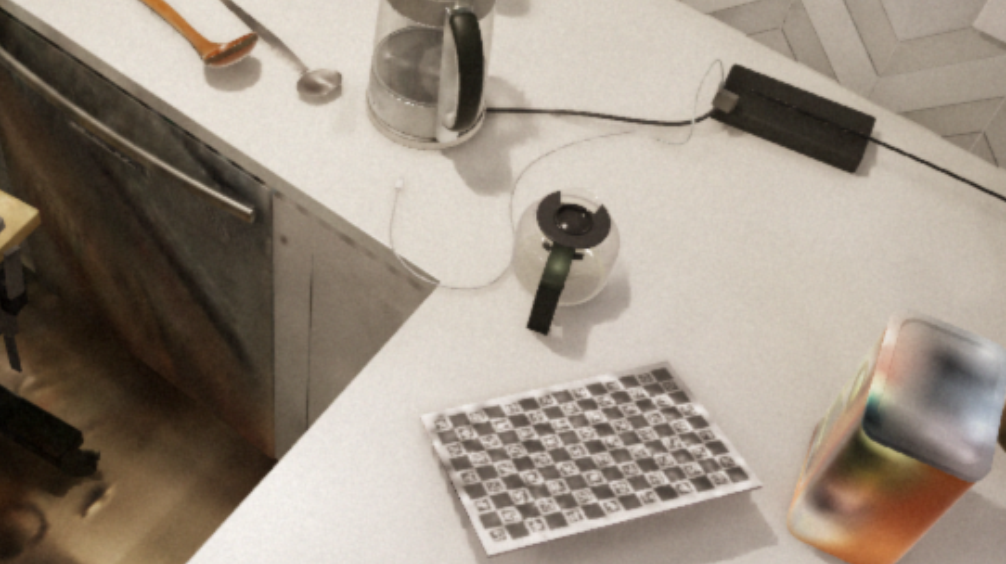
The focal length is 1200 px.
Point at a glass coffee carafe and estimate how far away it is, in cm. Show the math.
Position in the image: (565, 223)
Edge pixels: (521, 283), (610, 211)
Size in the image = √((610 - 521)² + (283 - 211)²) = 114 px
Physical size ≈ 13.1 cm
Depth = focal length · physical size / size in the image = 1200 · 13.1 / 114 = 137.9 cm
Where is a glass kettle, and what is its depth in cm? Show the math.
Position in the image: (448, 64)
Edge pixels: (376, 20), (493, 35)
Size in the image = √((493 - 376)² + (35 - 20)²) = 118 px
Physical size ≈ 14.0 cm
Depth = focal length · physical size / size in the image = 1200 · 14.0 / 118 = 142.4 cm
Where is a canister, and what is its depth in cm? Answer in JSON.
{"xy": [925, 416], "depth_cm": 109.4}
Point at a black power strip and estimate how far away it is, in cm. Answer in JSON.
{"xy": [819, 140], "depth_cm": 156.0}
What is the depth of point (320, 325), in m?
1.708
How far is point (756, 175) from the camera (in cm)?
155.4
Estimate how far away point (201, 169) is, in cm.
161.7
